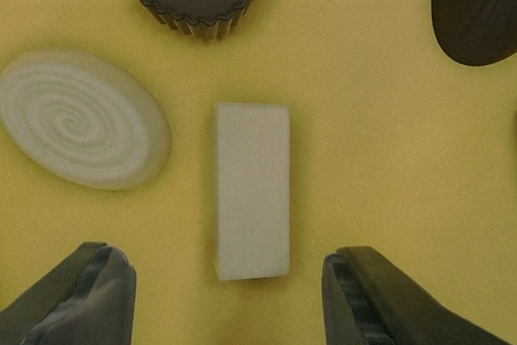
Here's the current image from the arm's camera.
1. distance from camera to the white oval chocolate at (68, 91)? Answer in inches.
7 inches
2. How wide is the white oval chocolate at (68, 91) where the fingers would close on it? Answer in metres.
0.03 metres
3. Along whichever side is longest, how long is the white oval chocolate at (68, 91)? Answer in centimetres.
4 centimetres
